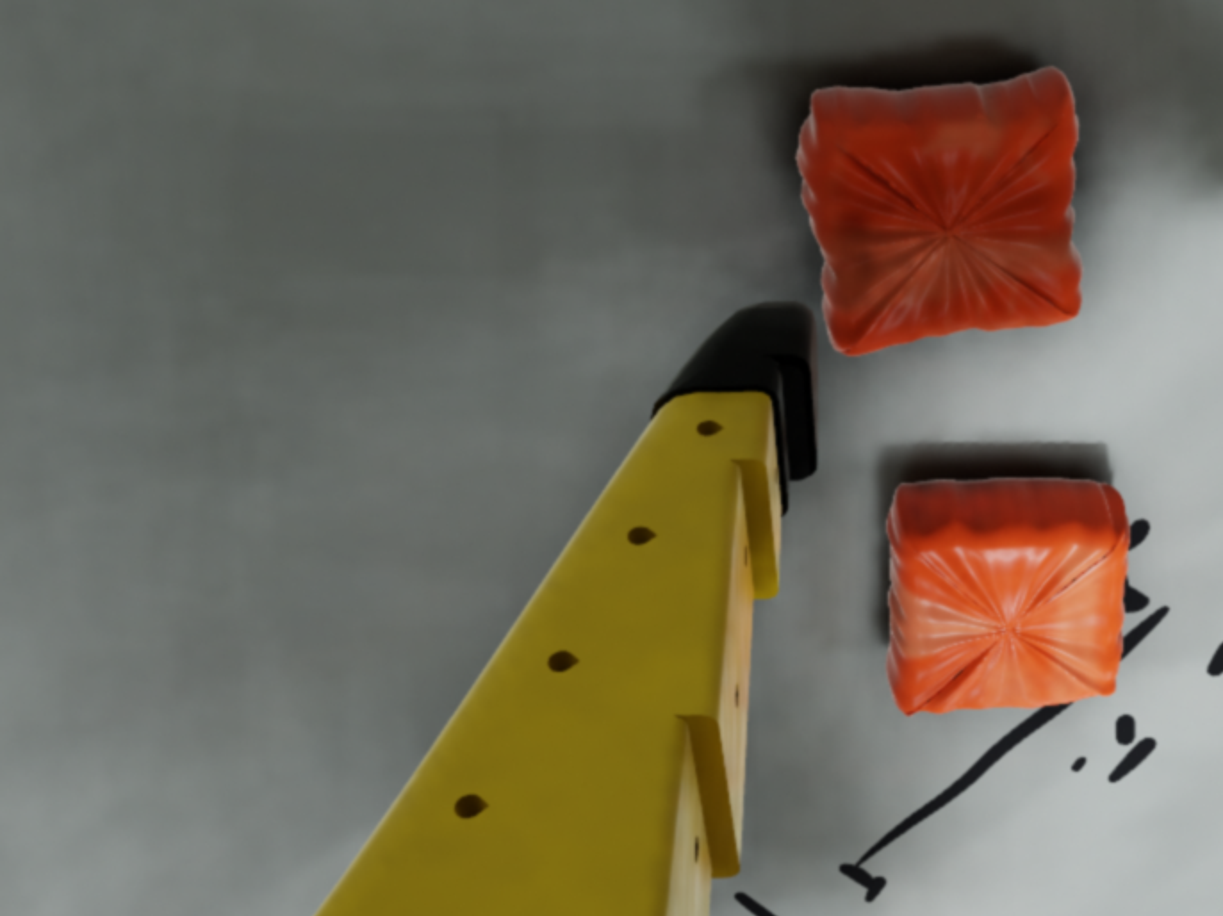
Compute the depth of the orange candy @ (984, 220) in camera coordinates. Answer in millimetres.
Approximately 129 millimetres.
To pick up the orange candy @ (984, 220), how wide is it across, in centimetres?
Looks like 2.0 centimetres.
